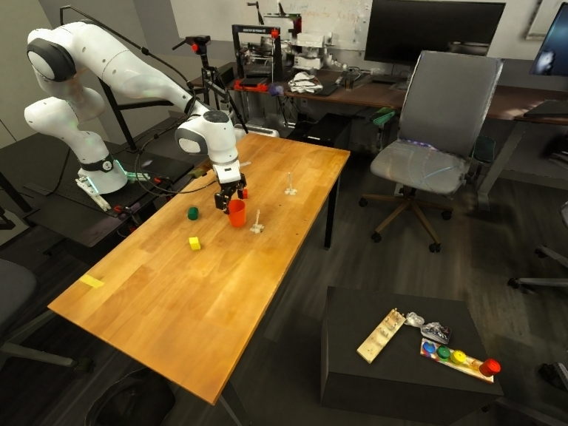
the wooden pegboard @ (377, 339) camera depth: 93 cm
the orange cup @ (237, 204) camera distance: 103 cm
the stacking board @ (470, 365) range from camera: 86 cm
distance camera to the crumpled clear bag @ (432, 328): 93 cm
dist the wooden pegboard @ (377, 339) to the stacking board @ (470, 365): 28 cm
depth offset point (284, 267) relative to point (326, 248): -93 cm
